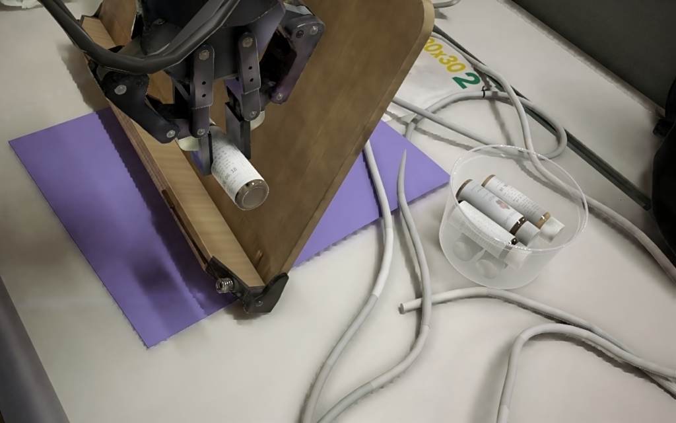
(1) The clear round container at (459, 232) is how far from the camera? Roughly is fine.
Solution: approx. 55 centimetres
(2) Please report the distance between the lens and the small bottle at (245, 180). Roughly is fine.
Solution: approx. 41 centimetres
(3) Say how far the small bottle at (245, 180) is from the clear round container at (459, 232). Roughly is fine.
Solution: approx. 22 centimetres
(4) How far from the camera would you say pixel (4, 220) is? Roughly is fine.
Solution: approx. 55 centimetres
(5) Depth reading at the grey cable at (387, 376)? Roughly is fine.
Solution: approx. 49 centimetres
